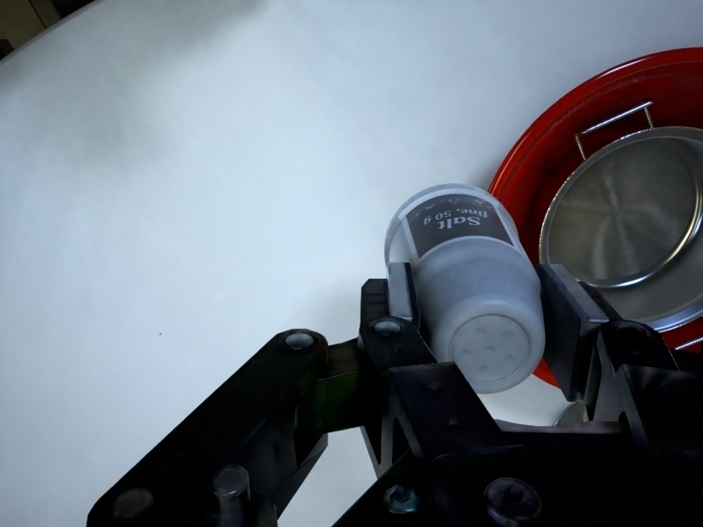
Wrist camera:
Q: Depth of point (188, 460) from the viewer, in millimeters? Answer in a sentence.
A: The camera is separated from point (188, 460) by 89 mm.
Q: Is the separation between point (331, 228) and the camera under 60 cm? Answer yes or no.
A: Yes.
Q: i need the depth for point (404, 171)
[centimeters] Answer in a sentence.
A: In this image, the depth of point (404, 171) is roughly 30.2 cm.
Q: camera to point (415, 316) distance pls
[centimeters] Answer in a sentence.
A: From where the picture was taken, point (415, 316) is about 13.2 cm away.
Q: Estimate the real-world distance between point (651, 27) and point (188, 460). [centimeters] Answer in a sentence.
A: distance from point (651, 27) to point (188, 460) is roughly 28.4 cm
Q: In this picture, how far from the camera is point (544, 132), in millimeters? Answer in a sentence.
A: Point (544, 132) lies at roughly 241 mm from the camera.
